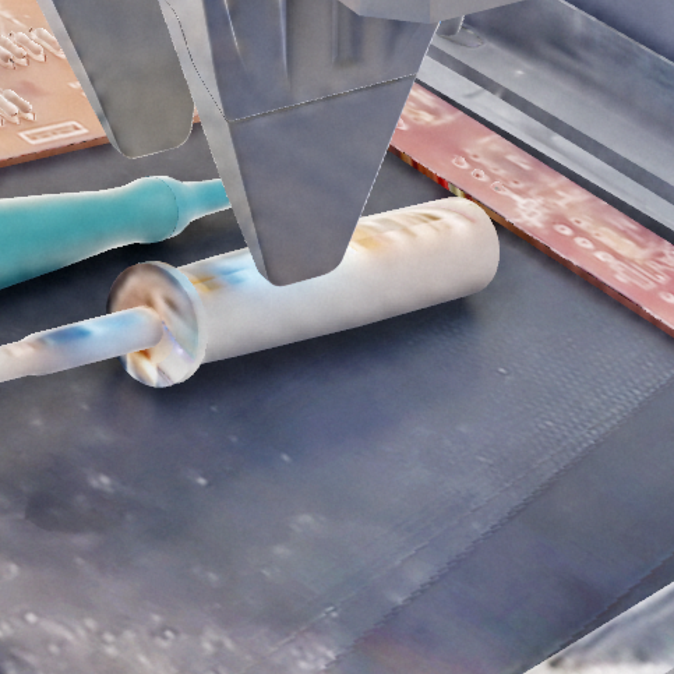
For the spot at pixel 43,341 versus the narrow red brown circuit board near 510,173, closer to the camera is the spot at pixel 43,341.
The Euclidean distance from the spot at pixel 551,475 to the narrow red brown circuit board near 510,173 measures 4 inches.
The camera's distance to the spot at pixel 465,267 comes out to 25 inches.
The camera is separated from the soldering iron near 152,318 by 23 inches.
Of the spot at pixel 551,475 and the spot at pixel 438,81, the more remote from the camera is the spot at pixel 438,81.
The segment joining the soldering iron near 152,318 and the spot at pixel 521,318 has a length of 3 inches.
